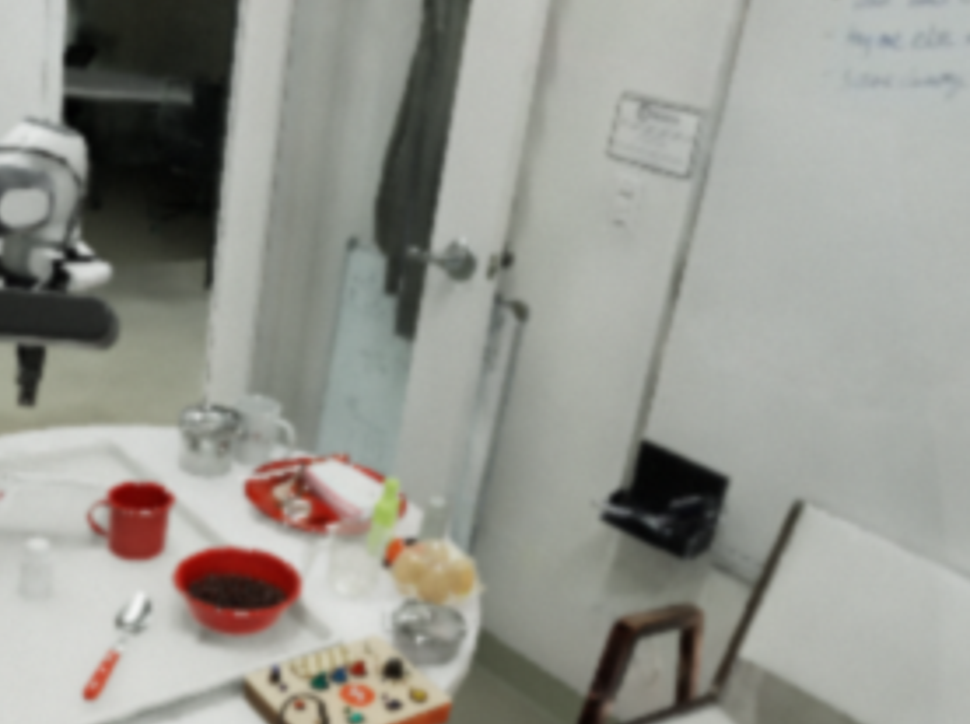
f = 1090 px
Estimate the red bowl near (229, 557)'s real width, not how big it looks in the image.
(1) 0.04 metres
(2) 0.08 metres
(3) 0.02 metres
(4) 0.16 metres
Answer: 4
Which one's nearer, the wooden busy board near (365, 690) or the red bowl near (229, 557)?
(1) the red bowl
(2) the wooden busy board
Answer: 2
